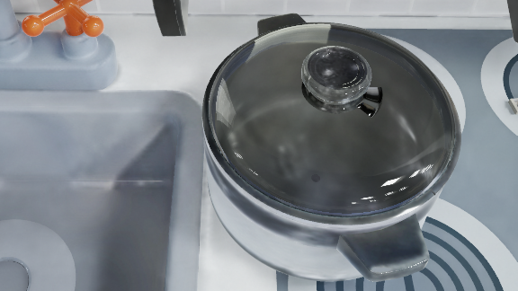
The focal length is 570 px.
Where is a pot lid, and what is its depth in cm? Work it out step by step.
Pixel: (340, 99)
Opposite edges: (202, 125), (460, 125)
Size in the image = 460 - 202 = 258 px
True size ≈ 11.8 cm
Depth = focal length × true size / size in the image = 570 × 11.8 / 258 = 26.1 cm
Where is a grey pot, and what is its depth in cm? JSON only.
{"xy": [273, 239], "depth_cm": 25.9}
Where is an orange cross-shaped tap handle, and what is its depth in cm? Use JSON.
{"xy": [77, 27], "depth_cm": 34.4}
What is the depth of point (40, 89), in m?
0.364
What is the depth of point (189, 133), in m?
0.339
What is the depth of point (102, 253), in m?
0.363
